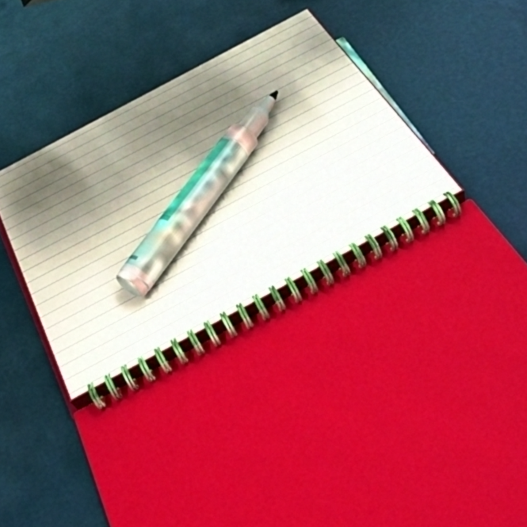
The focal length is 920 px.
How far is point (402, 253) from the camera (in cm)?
42.3
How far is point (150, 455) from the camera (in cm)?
39.4
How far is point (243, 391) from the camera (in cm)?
40.1
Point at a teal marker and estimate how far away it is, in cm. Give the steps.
Position in the image: (135, 282)
Opposite edges: (188, 180), (215, 200)
Apparent span = √((215 - 188)² + (200 - 180)²) = 34 px
Physical span ≈ 1.6 cm
Distance from the camera = focal length · physical span / apparent span = 920 · 1.6 / 34 = 43.3 cm
